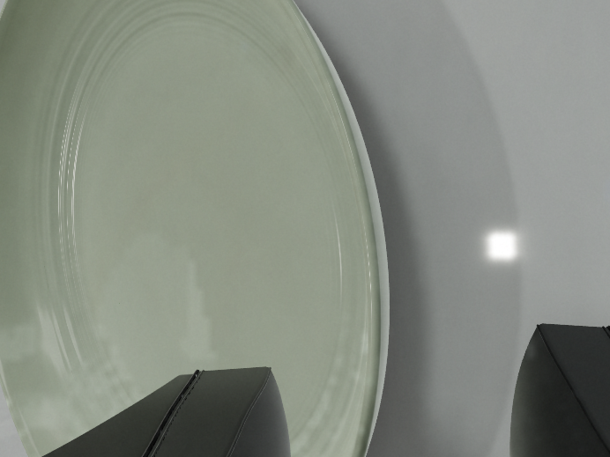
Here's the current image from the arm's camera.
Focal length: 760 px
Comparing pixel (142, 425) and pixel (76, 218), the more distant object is pixel (76, 218).
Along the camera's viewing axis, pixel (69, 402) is 27.4 centimetres out.
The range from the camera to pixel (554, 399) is 8.9 centimetres.
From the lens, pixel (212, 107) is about 21.5 centimetres away.
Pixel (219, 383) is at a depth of 10.0 centimetres.
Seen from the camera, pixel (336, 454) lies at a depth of 18.5 centimetres.
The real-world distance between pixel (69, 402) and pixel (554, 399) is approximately 21.9 centimetres.
